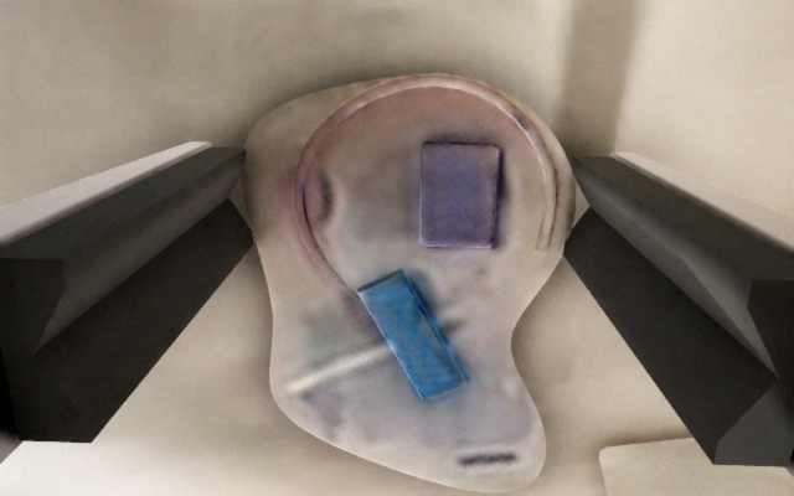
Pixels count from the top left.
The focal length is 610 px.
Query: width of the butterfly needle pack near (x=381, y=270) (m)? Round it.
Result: 0.06
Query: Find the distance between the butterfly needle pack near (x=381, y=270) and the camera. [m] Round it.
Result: 0.12
